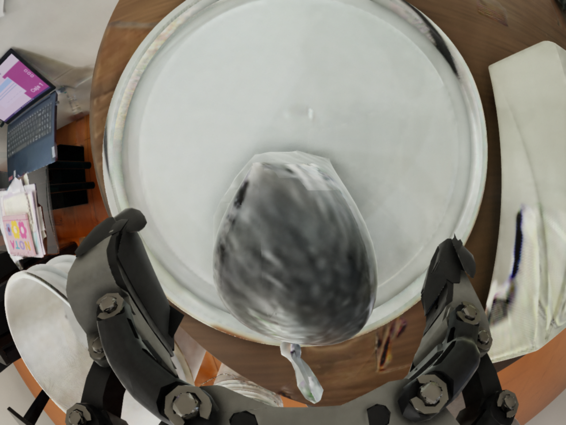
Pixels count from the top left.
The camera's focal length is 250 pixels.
What's the depth of point (127, 214) in this frame?
74 millimetres
How far from the pink notebook at (21, 233) is point (319, 169)?
944 millimetres
camera to the paper at (14, 203) distance pls
479 millimetres
Could you estimate how far the dark blue open laptop at (36, 139) is from the camera?
492 millimetres
In this picture, how far from the camera is the pink notebook at (21, 233)?
482 millimetres
Please determine whether point (311, 382) is closer to the camera than point (233, 55). Answer yes or no.
yes
Which of these is closer to the viewer: point (319, 169) or point (123, 245)?
point (123, 245)
depth of point (451, 117)
158 millimetres
